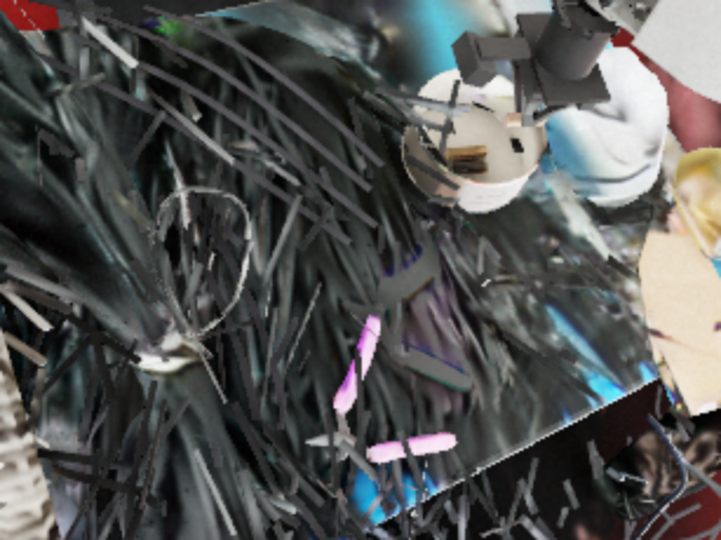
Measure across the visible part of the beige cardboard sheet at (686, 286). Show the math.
True size ≈ 28.6 cm
Edge pixels: (664, 178), (711, 410)
Apparent size = √((711 − 664)² + (410 − 178)²) = 237 px
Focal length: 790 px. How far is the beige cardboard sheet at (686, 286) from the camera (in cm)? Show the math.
Distance from the camera = focal length × true size ÷ apparent size = 790 × 28.6 ÷ 237 = 95.3 cm
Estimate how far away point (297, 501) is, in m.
0.662
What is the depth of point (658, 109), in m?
0.933
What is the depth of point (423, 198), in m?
0.879
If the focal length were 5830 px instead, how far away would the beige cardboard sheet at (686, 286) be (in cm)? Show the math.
Distance from the camera = focal length × true size ÷ apparent size = 5830 × 28.6 ÷ 237 = 703.5 cm
